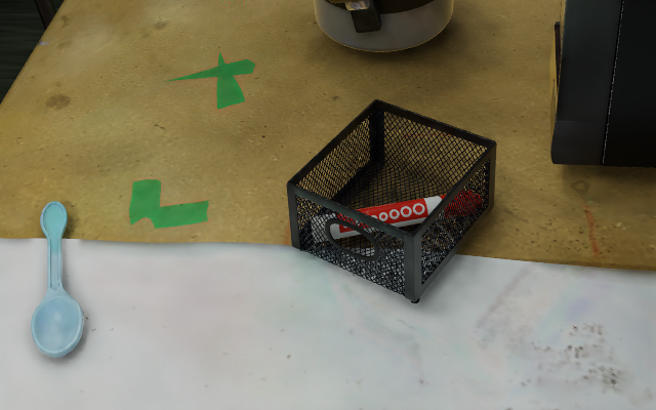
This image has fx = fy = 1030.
Input: Who's farther from the camera here, the spot at pixel (106, 1) or the spot at pixel (547, 291)?
Output: The spot at pixel (106, 1), by depth.
Input: Which one is more distant from the lens: the spot at pixel (224, 299) or the spot at pixel (344, 101)?
Output: the spot at pixel (344, 101)
Input: The spot at pixel (82, 119) vs the spot at pixel (277, 347): is the first one farther from the camera?
Output: Yes
Input: Estimate how far from the lens the black mesh basket at (302, 240) is. Measure in inches.
Output: The camera is 28.6 inches from the black mesh basket at (302, 240).
